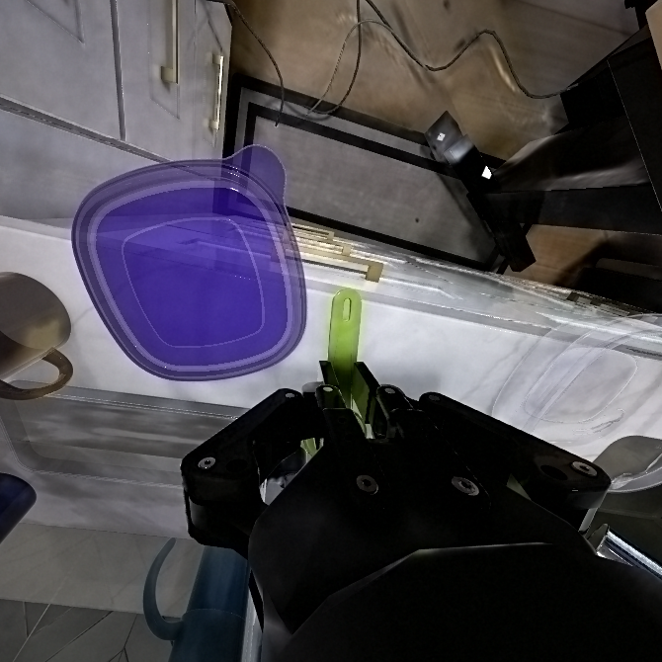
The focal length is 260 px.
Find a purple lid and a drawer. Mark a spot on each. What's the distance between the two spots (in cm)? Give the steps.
Purple lid: pixel (187, 234), depth: about 19.8 cm
Drawer: pixel (215, 36), depth: about 63.4 cm
Difference in the image plane: about 64.9 cm
Depth difference = 63.4 - 19.8 = 43.6 cm
Total distance = sqrt(difference in the image plane^2 + depth difference^2) = sqrt(64.9^2 + 43.6^2) = 78.2 cm
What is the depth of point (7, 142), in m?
0.26
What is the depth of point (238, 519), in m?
0.07
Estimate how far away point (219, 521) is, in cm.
7.2
